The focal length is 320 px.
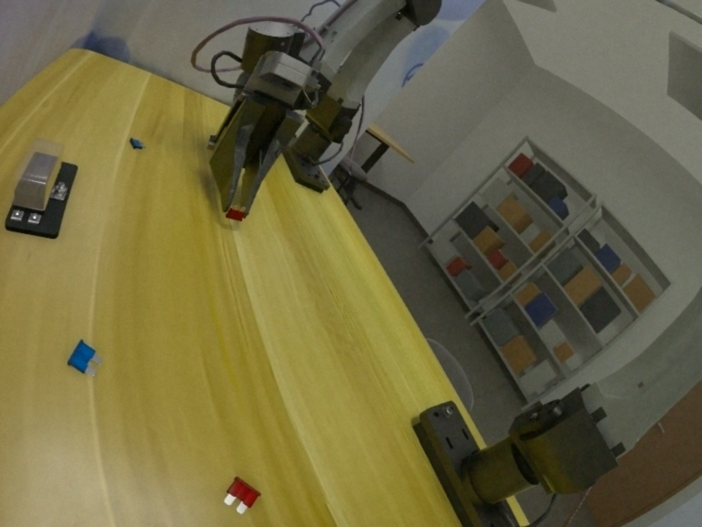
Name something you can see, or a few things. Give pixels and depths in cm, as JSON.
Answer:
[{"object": "red fuse", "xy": [251, 496], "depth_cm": 15.4}, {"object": "clear box", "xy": [33, 184], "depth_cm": 14.5}, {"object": "blue fuse", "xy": [83, 351], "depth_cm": 14.3}]

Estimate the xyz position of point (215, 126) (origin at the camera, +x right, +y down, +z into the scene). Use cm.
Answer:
(-24.4, -24.6, 50.2)

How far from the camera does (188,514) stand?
0.12 metres

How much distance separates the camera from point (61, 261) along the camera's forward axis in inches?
6.58

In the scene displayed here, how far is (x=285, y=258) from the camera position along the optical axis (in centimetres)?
37.3

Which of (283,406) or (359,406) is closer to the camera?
(283,406)

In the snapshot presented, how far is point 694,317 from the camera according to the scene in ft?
0.46

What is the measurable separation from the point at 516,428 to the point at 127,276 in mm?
351

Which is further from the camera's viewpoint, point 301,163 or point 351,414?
point 301,163

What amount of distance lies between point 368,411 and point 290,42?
41.7cm

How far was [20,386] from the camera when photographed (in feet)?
0.33

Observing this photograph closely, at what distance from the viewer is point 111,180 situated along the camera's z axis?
25.2cm

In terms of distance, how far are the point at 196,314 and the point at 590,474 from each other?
1.131 feet

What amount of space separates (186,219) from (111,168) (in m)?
0.11

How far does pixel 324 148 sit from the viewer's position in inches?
23.59

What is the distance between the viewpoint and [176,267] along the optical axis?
0.819 feet

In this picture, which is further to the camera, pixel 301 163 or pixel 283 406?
pixel 301 163

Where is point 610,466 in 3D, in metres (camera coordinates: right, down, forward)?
(0.203, 0.158, 0.154)
